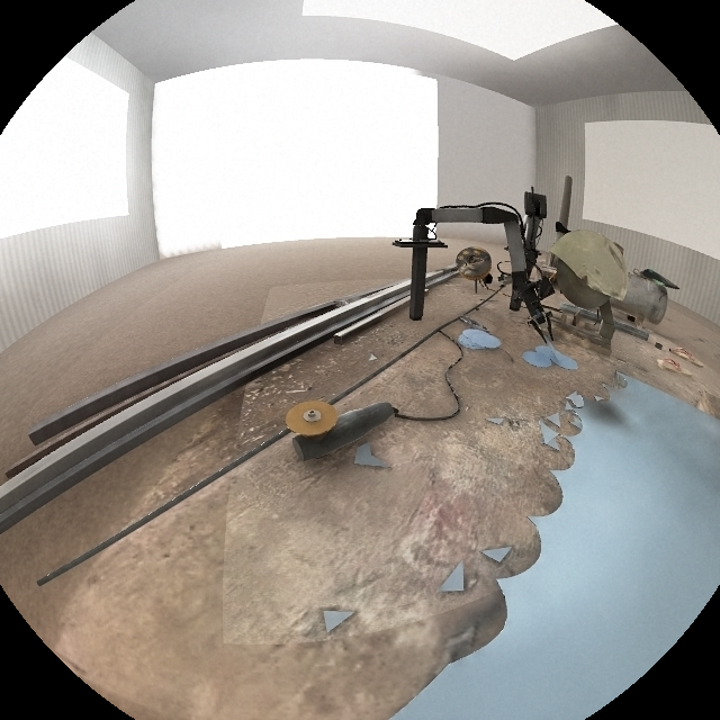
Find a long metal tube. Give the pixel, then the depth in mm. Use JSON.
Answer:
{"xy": [393, 308], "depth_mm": 1262}

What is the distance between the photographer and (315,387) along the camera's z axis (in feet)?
2.58

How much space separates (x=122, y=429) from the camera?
539mm

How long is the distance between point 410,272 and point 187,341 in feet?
5.33

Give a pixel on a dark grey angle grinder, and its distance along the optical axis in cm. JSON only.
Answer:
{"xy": [314, 439], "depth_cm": 52.8}

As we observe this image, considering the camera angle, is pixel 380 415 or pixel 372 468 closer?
pixel 372 468

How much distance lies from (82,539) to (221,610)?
0.33 metres

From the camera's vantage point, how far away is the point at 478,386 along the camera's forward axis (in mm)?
785

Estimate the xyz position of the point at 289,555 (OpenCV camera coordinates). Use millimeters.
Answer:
(-109, 302, 374)

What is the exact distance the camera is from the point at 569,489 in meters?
0.36

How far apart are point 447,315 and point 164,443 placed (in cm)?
119.8

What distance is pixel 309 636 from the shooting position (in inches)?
10.22

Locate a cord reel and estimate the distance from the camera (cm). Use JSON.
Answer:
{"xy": [467, 261], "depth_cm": 169.2}

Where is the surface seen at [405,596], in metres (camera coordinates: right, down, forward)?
(0.064, 0.334, 0.315)

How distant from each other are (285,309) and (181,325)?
52.5 centimetres

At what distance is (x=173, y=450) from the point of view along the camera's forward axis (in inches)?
21.63

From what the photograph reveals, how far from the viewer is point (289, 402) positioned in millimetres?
727

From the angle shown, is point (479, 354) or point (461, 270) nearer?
point (479, 354)

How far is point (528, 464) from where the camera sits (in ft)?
1.71

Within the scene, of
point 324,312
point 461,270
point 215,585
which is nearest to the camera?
point 215,585
